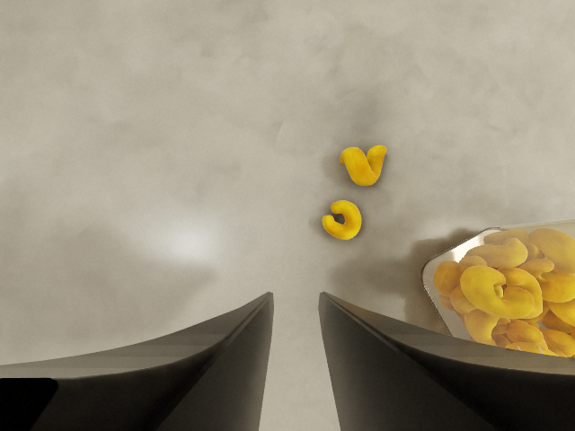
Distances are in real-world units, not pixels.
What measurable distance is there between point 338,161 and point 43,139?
10.81 inches

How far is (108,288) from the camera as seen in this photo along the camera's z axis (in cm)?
17.6

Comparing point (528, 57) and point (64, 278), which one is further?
point (528, 57)

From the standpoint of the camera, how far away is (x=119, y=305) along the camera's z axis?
174mm

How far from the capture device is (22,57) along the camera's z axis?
202mm

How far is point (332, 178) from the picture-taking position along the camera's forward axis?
0.19 metres

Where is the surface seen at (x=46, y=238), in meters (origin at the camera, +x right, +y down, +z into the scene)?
(-0.211, 0.020, 0.181)

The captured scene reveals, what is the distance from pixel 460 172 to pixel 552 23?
195mm

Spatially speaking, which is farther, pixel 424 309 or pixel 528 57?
pixel 528 57

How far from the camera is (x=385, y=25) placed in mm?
205

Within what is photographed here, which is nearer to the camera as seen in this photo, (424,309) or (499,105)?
(424,309)

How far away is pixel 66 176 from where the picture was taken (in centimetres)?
18.8

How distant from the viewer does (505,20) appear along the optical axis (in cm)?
20.5

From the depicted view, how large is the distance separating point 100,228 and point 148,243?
0.150ft

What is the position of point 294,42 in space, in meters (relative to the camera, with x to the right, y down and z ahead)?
(0.007, -0.174, 0.203)

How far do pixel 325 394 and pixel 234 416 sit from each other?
173 mm

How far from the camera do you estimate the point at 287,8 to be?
0.21 meters
